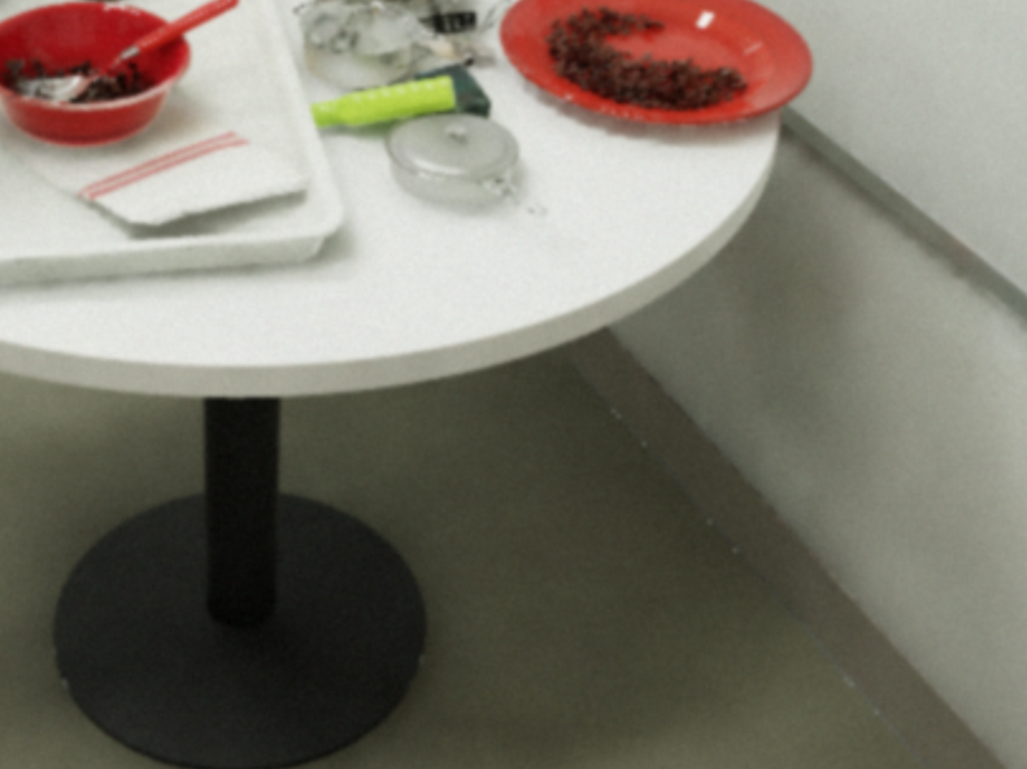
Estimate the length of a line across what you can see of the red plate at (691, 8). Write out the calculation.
Real size ≈ 25.8 cm
Edge pixels: (501, 27), (811, 71)
Size in pixels = √((811 − 501)² + (71 − 27)²) = 313 px
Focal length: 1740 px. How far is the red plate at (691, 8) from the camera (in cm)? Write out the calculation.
Depth = focal length × real size / size in pixels = 1740 × 25.8 / 313 = 143.4 cm
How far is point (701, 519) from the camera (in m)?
2.06
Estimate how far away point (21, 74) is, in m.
1.36
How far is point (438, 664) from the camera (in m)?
1.85
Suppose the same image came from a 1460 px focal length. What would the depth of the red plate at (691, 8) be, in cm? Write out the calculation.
Depth = focal length × real size / size in pixels = 1460 × 25.8 / 313 = 120.3 cm
